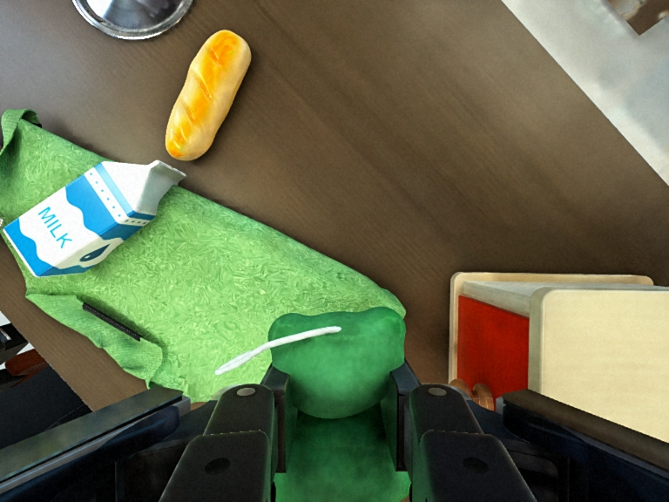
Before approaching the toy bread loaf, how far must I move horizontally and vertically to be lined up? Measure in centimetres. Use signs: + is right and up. (-9.4, 14.2)
